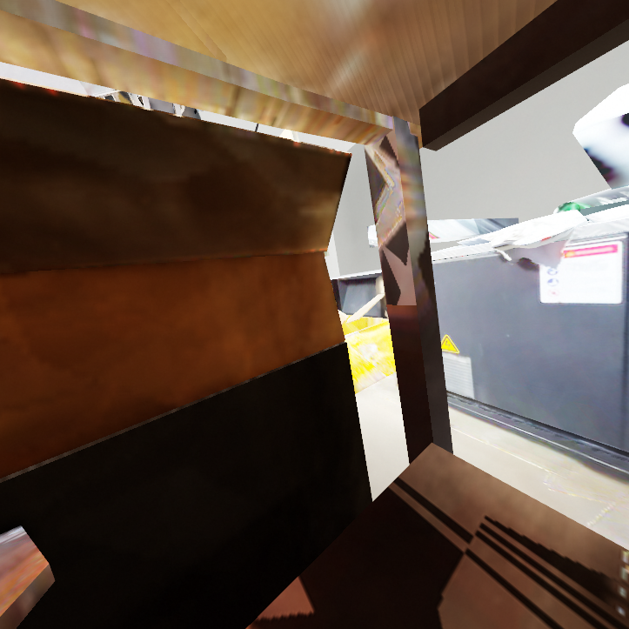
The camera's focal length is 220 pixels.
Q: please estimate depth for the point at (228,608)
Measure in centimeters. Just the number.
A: 23.4
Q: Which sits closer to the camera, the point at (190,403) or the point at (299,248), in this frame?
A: point at (190,403)
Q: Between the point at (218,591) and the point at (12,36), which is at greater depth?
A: point at (218,591)
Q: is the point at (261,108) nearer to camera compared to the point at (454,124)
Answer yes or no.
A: Yes
